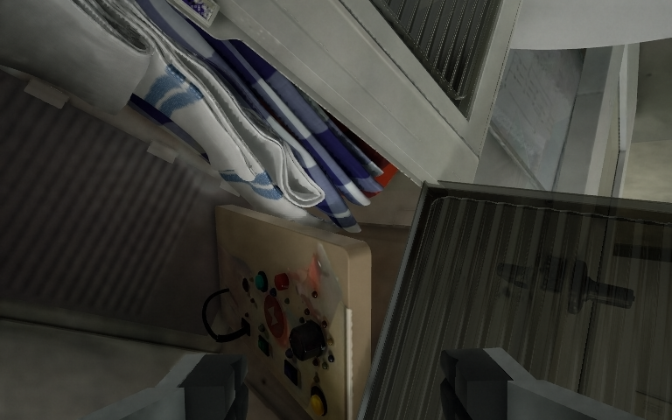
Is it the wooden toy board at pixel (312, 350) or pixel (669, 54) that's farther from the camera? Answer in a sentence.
As for the wooden toy board at pixel (312, 350) and pixel (669, 54), the farther away is pixel (669, 54).
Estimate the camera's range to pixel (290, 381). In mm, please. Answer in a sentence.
Measured from the camera, pixel (290, 381) is 289 millimeters away.
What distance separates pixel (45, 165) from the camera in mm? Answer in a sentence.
The camera is separated from pixel (45, 165) by 319 millimeters.
